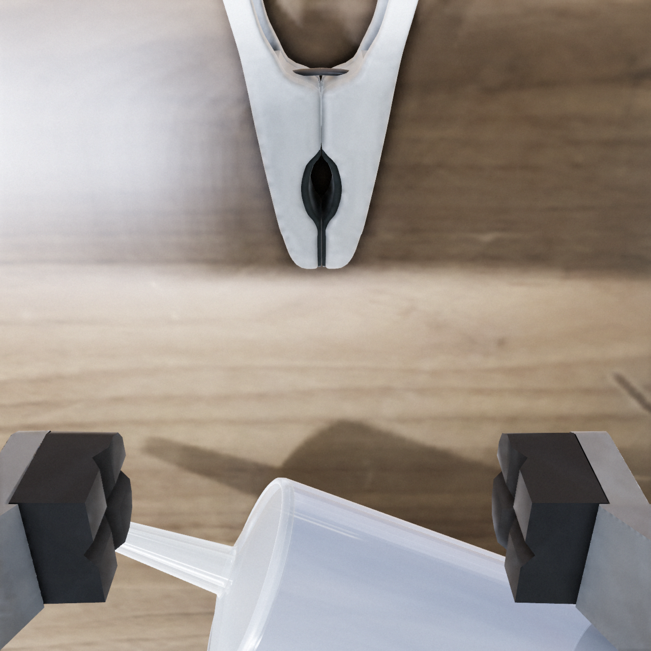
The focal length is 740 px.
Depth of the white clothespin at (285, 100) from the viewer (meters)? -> 0.124 m
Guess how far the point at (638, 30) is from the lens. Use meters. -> 0.134 m
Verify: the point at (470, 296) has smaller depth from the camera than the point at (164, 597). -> yes
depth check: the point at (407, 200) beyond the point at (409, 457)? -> no
